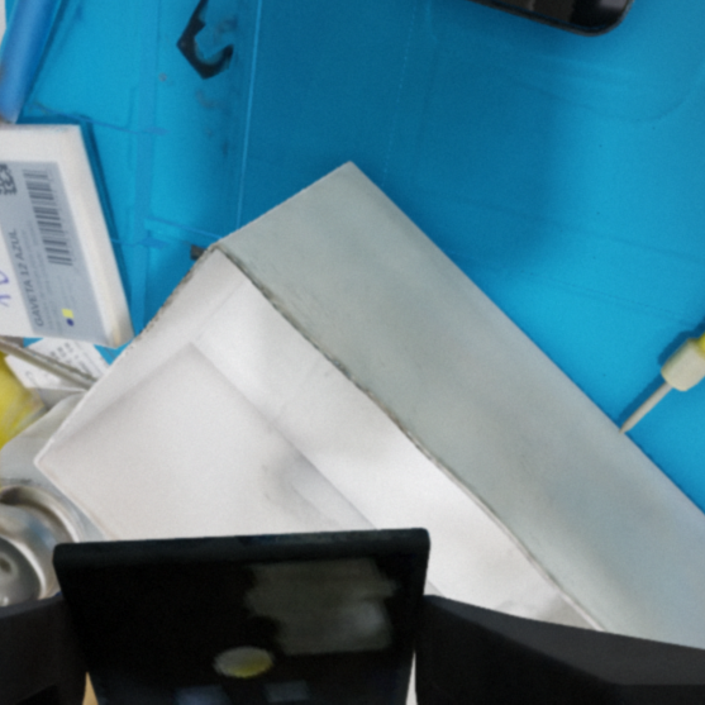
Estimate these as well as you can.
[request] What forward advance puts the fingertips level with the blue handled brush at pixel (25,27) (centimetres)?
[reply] In the pointing direction, the distance still to close between the jaws and the blue handled brush at pixel (25,27) is 18.5 centimetres.
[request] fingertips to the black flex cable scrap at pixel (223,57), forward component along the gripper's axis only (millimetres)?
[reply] The axial distance from the jaws to the black flex cable scrap at pixel (223,57) is 183 millimetres.
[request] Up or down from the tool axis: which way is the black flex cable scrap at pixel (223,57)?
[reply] In the tool frame, the vertical direction toward the black flex cable scrap at pixel (223,57) is up.
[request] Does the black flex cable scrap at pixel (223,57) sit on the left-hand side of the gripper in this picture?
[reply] Yes
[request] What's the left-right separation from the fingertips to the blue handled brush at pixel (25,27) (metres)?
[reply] Centering the tool tip on the blue handled brush at pixel (25,27) calls for a sideways translation of 0.079 metres left.
